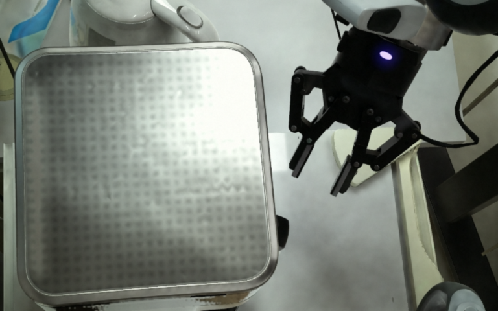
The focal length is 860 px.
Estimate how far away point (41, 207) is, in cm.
64.9
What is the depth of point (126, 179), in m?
0.662
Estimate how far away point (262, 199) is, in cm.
67.0
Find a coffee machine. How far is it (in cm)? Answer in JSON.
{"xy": [127, 229], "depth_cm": 65.2}
